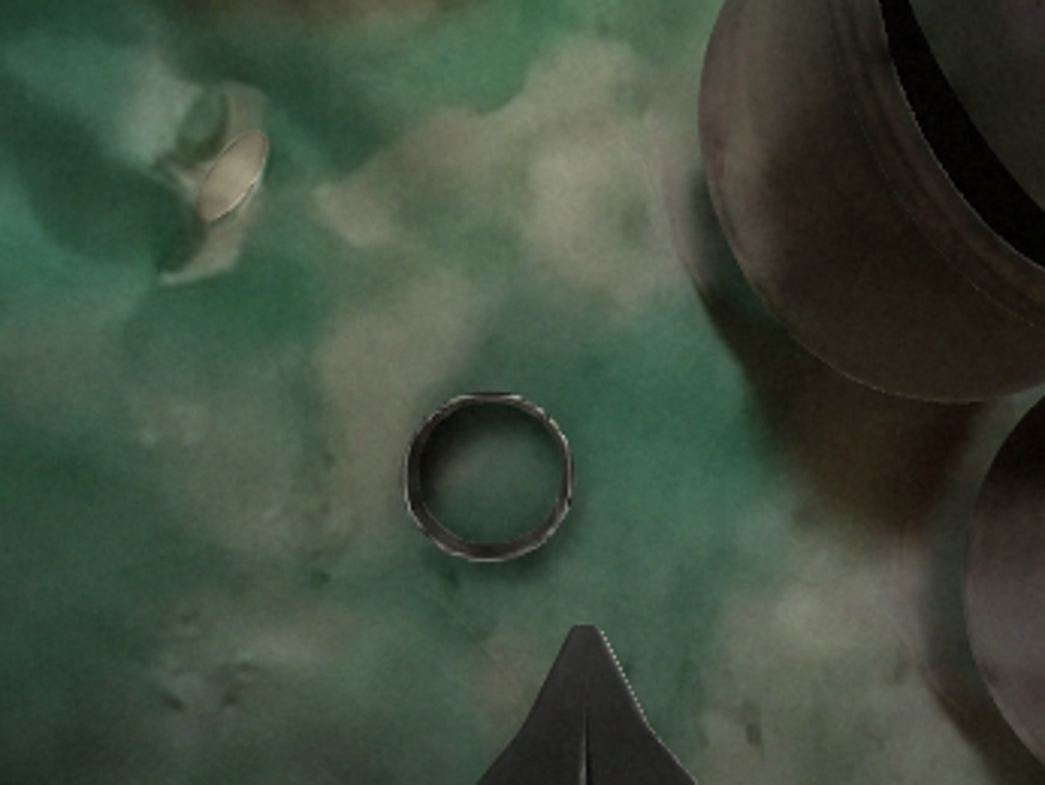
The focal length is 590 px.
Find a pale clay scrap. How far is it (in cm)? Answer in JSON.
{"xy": [240, 167], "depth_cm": 20.8}
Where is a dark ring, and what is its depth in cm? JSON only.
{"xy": [481, 554], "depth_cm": 20.0}
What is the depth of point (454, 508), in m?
0.220
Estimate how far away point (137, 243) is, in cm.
20.5
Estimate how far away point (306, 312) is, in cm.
21.3
